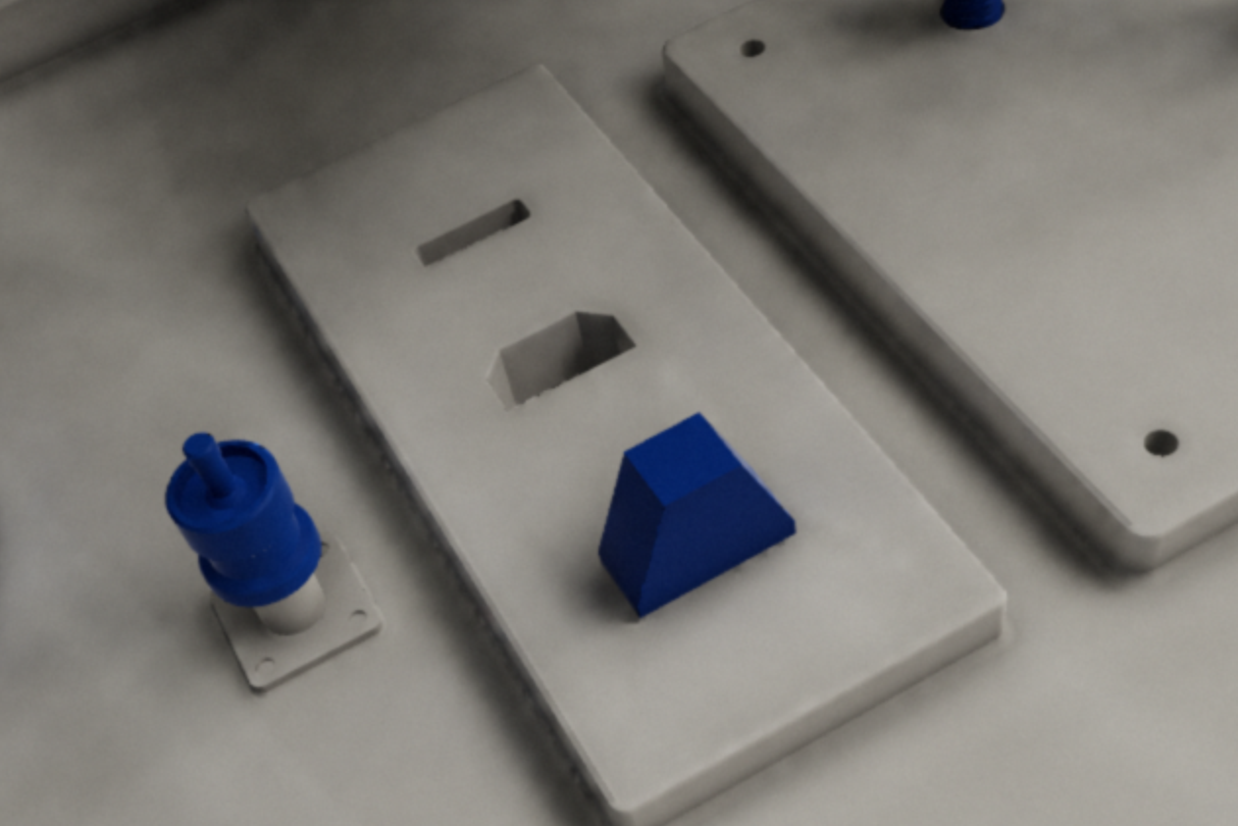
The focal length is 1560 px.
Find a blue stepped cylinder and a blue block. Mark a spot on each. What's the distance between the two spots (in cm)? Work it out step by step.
Blue stepped cylinder: pixel (252, 501), depth ~ 17.2 cm
Blue block: pixel (671, 511), depth ~ 16.4 cm
Offset in the image plane ~ 4.6 cm
Depth offset = 17.2 - 16.4 = 0.8 cm
Straight-line distance = sqrt(offset in the image plane**2 + depth offset**2) = sqrt(4.6**2 + 0.8**2) = 4.7 cm
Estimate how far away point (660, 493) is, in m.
0.163
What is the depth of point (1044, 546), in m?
0.182
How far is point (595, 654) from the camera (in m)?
0.174
